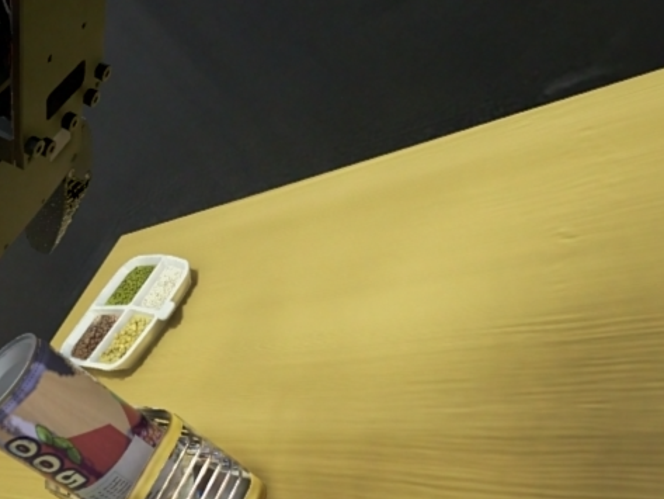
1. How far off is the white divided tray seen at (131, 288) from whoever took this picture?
0.808 m
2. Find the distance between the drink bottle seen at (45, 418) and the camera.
0.374 m
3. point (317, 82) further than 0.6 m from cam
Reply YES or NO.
YES
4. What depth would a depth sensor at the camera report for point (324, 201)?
0.712 m
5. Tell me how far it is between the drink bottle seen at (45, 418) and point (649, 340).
0.352 m
